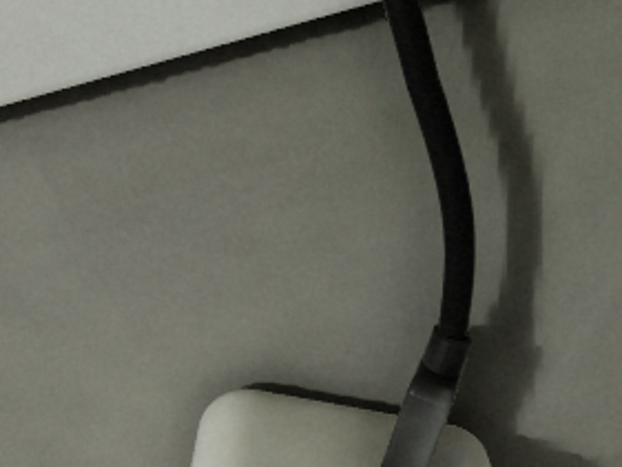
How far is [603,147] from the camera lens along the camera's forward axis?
0.112m

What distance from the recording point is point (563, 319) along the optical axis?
0.404 feet

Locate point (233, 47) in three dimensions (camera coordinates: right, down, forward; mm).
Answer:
(-10, -23, 106)

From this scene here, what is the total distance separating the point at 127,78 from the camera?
0.107 m

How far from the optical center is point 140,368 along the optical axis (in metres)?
0.126

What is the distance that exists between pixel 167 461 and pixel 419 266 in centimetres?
5.2

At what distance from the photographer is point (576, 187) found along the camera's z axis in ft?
0.375

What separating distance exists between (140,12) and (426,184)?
0.143 ft

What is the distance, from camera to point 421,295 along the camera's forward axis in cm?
12.1

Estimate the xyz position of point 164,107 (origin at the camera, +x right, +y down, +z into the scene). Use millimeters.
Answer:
(-19, -16, 109)

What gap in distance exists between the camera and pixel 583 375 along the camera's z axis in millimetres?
127

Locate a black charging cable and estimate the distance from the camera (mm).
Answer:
[423, 91], 93 mm

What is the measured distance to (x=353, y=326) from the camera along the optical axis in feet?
0.405
